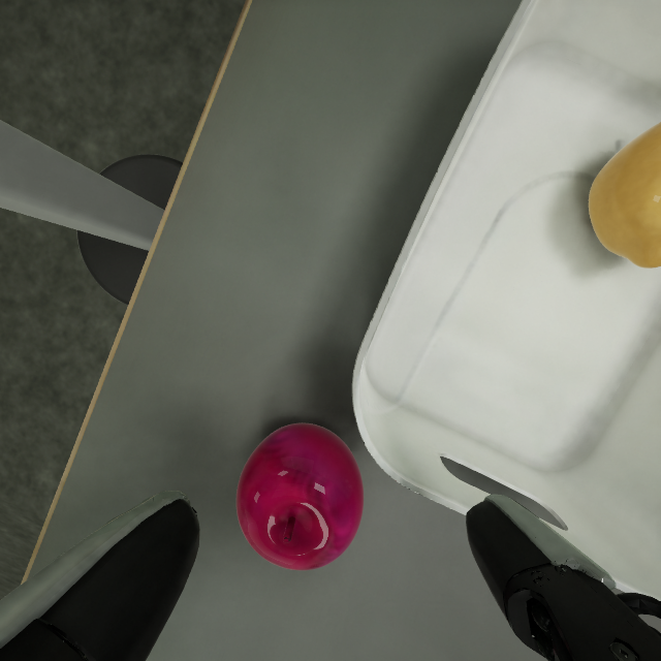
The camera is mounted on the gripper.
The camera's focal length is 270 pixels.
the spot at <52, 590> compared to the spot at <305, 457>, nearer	the spot at <52, 590>
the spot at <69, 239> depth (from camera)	99.4 centimeters
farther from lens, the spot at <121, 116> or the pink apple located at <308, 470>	the spot at <121, 116>
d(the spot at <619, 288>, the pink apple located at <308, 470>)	24.3 centimeters
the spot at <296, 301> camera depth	20.0 centimeters
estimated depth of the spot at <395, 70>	18.4 centimeters
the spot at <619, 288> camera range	18.9 centimeters
